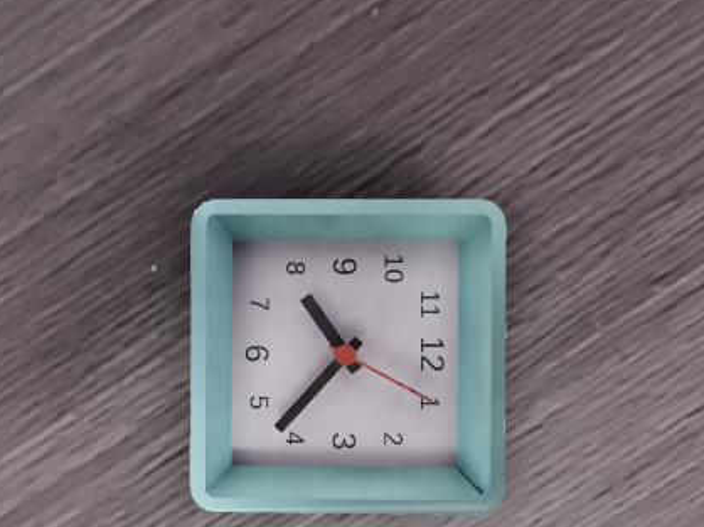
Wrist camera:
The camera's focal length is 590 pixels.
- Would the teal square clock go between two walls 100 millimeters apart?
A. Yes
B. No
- A
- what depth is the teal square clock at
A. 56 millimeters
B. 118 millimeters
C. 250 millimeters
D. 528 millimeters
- B
